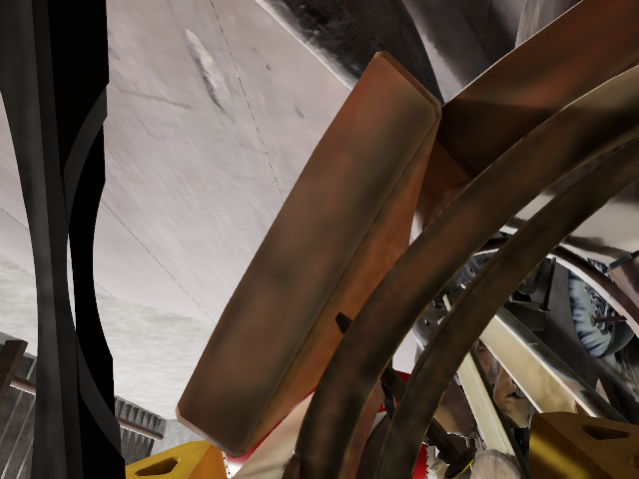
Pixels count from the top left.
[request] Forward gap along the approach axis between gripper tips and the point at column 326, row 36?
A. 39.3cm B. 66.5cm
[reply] A. 39.3cm
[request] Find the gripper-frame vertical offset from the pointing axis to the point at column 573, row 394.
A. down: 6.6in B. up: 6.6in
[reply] A. down: 6.6in
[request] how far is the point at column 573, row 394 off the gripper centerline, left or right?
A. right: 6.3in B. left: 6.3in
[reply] A. right: 6.3in
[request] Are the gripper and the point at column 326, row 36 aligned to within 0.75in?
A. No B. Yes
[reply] A. No
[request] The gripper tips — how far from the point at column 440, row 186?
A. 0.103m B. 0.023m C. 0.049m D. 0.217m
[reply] C. 0.049m
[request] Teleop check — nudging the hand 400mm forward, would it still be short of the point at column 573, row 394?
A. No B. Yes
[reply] A. No
